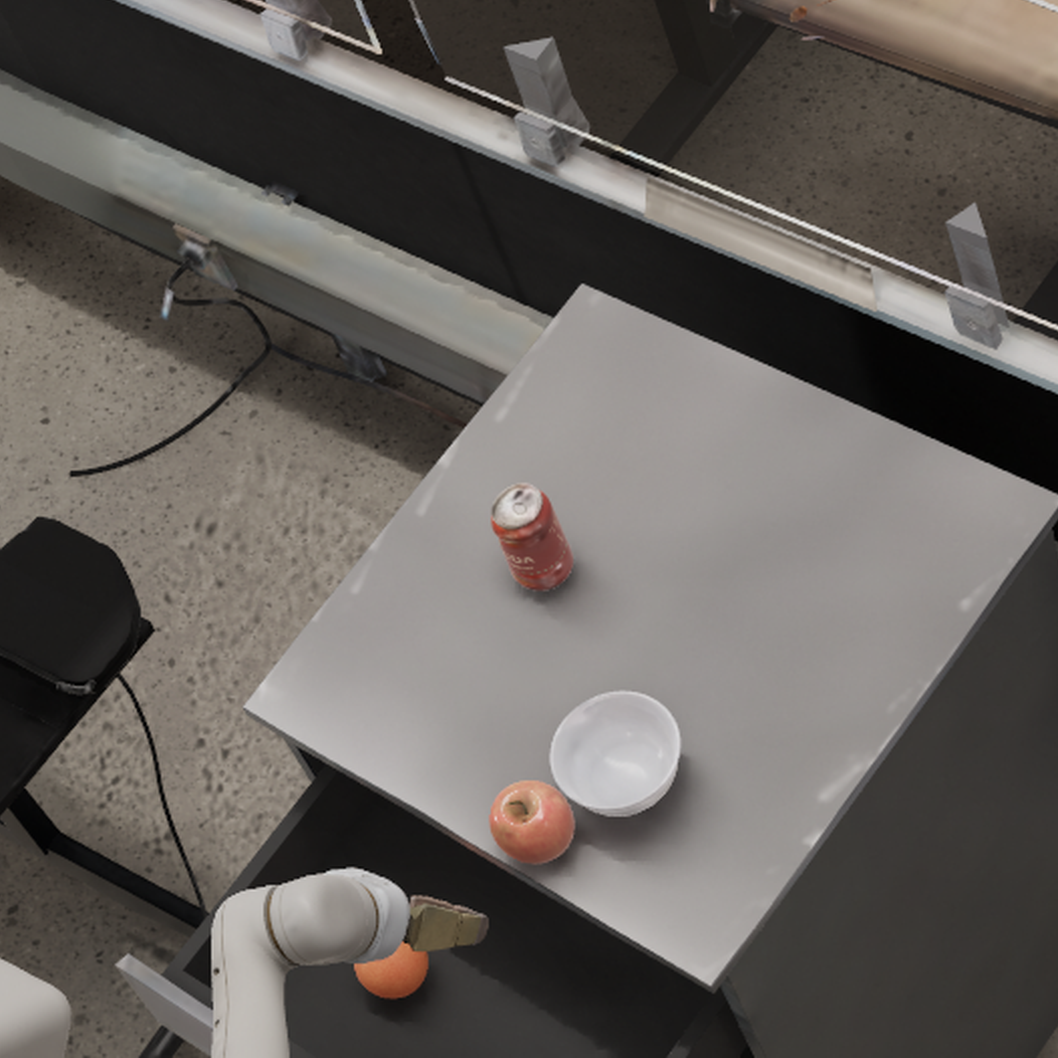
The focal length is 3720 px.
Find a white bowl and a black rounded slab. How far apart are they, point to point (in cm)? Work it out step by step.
White bowl: pixel (590, 745), depth ≈ 366.5 cm
Black rounded slab: pixel (49, 608), depth ≈ 420.3 cm
Gap across the image ≈ 61.7 cm
Depth gap = 420.3 − 366.5 = 53.8 cm
Distance = √(gap across the image² + depth gap²) = √(61.7² + 53.8²) = 81.9 cm
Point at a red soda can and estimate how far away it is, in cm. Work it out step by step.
Location: (538, 550)
Edges: (502, 549), (561, 524)
Size in the image = √((561 − 502)² + (549 − 524)²) = 64 px
True size ≈ 6.4 cm
Distance = focal length × true size ÷ size in the image = 3720 × 6.4 ÷ 64 = 372.0 cm
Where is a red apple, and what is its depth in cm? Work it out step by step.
Location: (517, 817)
Edges: (501, 790), (563, 852)
Size in the image = √((563 − 501)² + (852 − 790)²) = 88 px
True size ≈ 8.5 cm
Distance = focal length × true size ÷ size in the image = 3720 × 8.5 ÷ 88 = 359.3 cm
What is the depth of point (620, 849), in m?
3.62
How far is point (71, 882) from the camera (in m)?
4.80
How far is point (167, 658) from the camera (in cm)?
495.1
